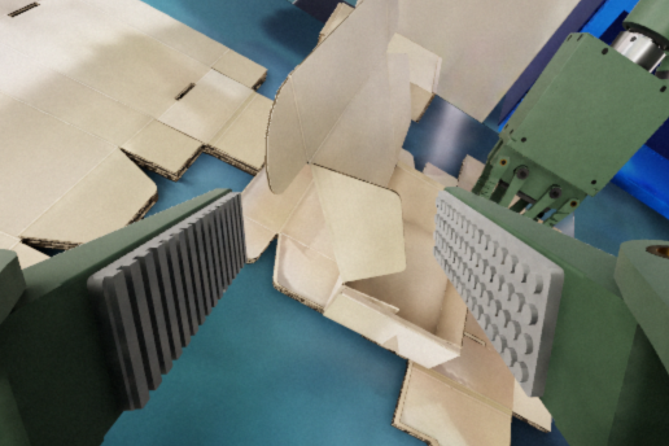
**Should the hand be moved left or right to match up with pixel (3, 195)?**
left

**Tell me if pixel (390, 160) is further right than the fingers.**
yes

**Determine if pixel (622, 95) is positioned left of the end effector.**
no

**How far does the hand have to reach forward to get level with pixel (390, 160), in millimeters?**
278 millimeters

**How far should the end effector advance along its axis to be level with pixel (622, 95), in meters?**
0.186 meters

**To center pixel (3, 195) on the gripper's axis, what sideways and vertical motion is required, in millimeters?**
260 millimeters to the left, then 22 millimeters down

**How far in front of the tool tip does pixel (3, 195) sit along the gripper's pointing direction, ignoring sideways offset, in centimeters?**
18.5 centimeters

